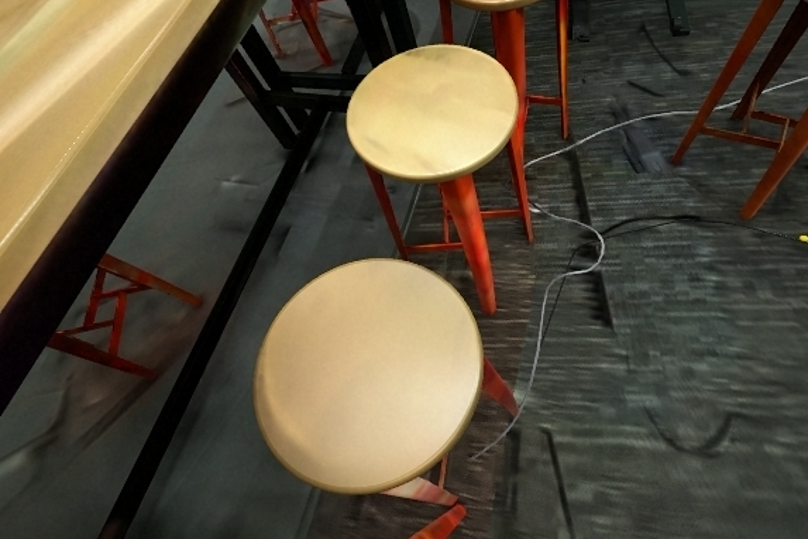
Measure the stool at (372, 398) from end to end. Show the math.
Actual span ≈ 32.5 cm
Edges: (311, 486), (451, 286)
Span in the image = √((451 − 311)² + (486 − 286)²) = 244 px
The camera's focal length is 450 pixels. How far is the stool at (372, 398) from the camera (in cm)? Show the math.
Distance from the camera = focal length × actual span ÷ span in the image = 450 × 32.5 ÷ 244 = 59.9 cm
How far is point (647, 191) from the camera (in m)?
1.44
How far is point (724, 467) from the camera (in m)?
1.06
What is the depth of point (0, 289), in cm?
45.3
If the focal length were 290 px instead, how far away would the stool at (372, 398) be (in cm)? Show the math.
Distance from the camera = focal length × actual span ÷ span in the image = 290 × 32.5 ÷ 244 = 38.6 cm
